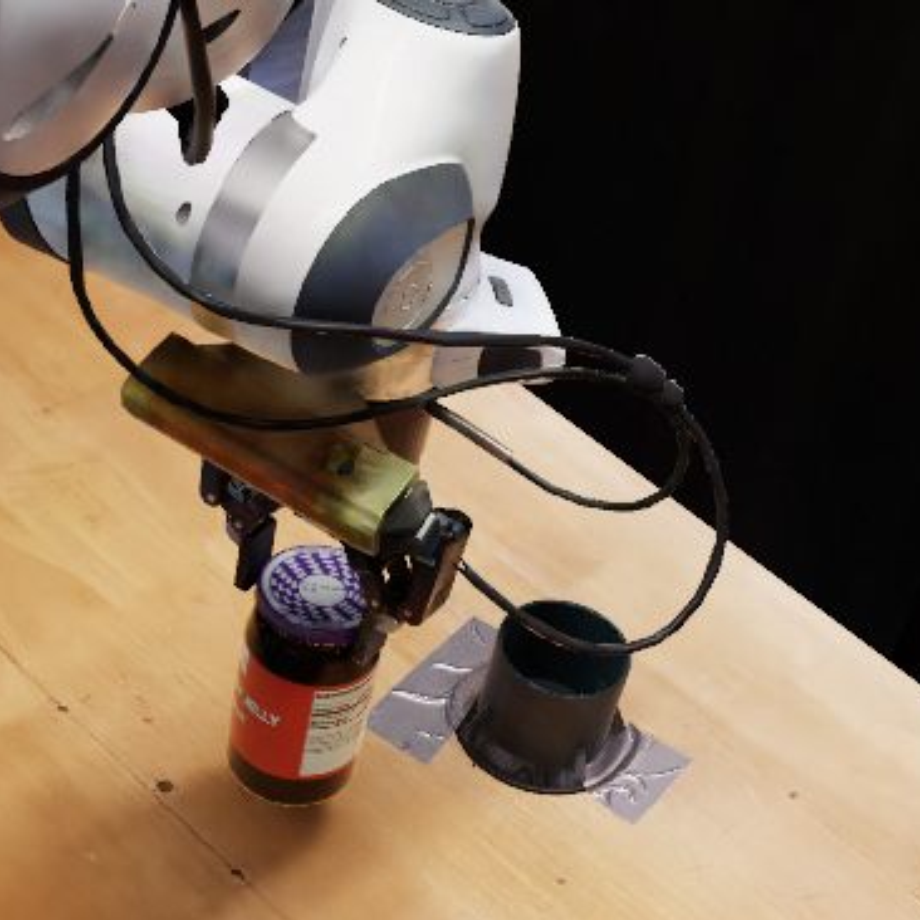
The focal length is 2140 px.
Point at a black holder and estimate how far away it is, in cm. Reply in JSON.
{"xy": [556, 735], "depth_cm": 122.2}
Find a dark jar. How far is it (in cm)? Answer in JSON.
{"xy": [277, 697], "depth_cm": 108.8}
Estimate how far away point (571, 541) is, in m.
1.404
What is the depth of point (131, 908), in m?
1.114
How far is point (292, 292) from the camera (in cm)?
79.7
